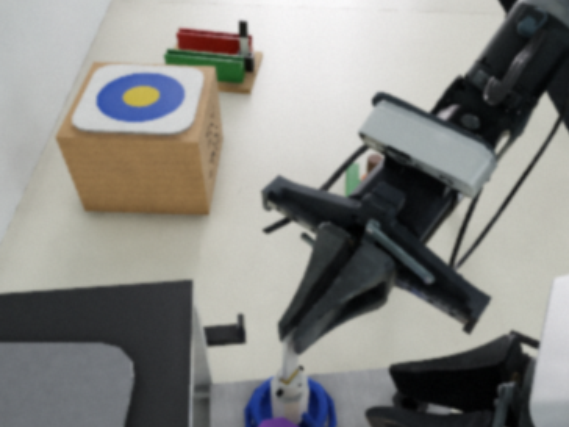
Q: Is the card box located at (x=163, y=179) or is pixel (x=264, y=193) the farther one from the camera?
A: The card box located at (x=163, y=179).
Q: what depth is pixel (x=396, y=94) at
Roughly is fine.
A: 80 cm.
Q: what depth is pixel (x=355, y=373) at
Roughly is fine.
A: 42 cm.
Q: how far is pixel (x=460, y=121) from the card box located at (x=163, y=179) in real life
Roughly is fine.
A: 33 cm.
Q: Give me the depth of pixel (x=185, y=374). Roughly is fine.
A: 30 cm.
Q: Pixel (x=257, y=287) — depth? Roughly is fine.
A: 55 cm.
